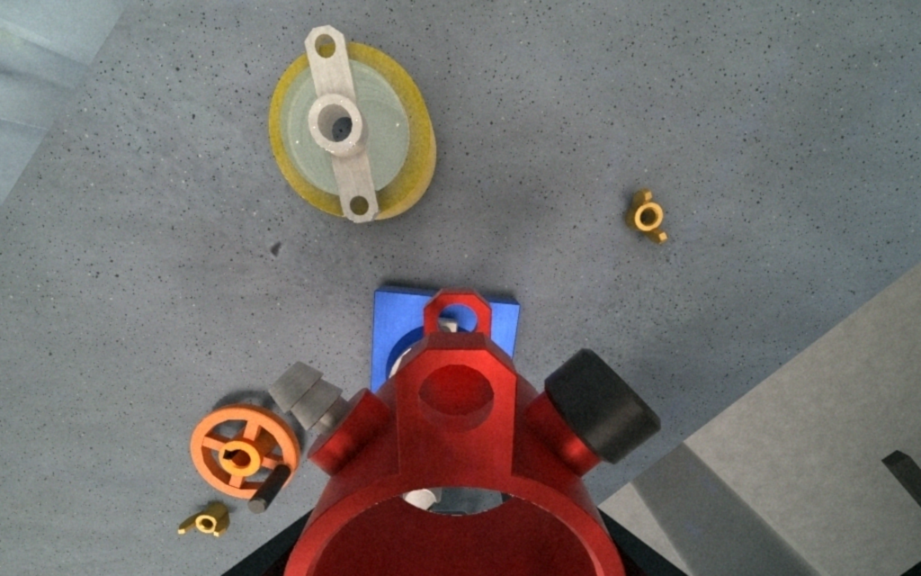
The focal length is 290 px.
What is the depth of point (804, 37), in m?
0.218
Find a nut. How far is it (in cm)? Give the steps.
Position in the image: (631, 220)
Opposite edges: (633, 200), (660, 243)
Apparent size = sqrt((660 - 633)^2 + (243 - 200)^2) = 51 px
True size: about 4.1 cm
Depth = focal length * true size / apparent size = 290 * 4.1 / 51 = 23.3 cm
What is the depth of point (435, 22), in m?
0.218
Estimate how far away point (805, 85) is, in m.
0.225
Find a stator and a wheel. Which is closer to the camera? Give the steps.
Stator: at (467, 392), depth: about 7.7 cm
Wheel: at (264, 423), depth: about 25.8 cm
Depths: 7.7 < 25.8
Closer: stator
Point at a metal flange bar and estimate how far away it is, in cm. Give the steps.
Position in the image: (333, 92)
Opposite edges: (295, 169), (387, 82)
Apparent size = sqrt((387 - 295)^2 + (169 - 82)^2) = 127 px
True size: about 7.9 cm
Depth = focal length * true size / apparent size = 290 * 7.9 / 127 = 18.0 cm
